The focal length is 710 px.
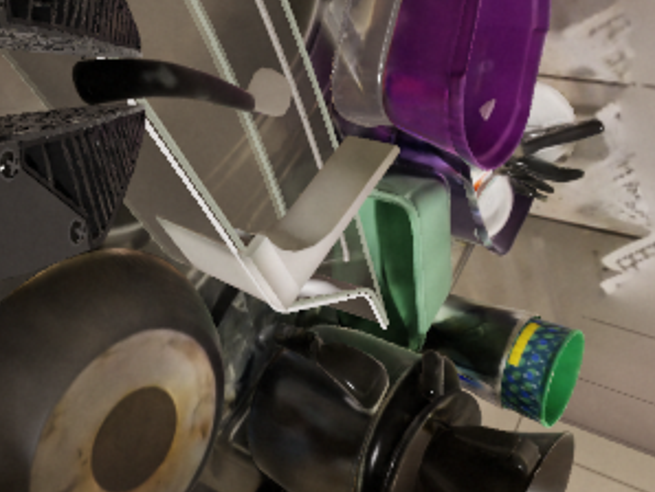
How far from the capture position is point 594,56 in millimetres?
663

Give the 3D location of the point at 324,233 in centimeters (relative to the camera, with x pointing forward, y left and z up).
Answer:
(43.7, 0.0, 0.8)

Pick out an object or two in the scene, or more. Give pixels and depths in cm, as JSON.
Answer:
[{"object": "grey frying pan", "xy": [53, 378], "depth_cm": 38.4}, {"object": "green cup", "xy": [535, 389], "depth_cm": 61.8}]

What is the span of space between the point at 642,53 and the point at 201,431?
1.643 feet

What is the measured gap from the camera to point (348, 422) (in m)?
0.55

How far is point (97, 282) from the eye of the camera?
0.42 metres

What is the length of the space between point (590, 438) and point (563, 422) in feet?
0.22

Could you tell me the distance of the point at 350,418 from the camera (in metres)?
0.55

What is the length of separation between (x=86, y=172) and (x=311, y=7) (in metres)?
0.43

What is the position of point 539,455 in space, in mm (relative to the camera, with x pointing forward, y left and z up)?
(485, -147, -144)

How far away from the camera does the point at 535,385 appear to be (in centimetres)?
61.8

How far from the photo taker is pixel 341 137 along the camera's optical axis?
2.015 ft

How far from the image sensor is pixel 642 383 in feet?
4.00

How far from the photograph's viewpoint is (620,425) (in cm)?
144.1
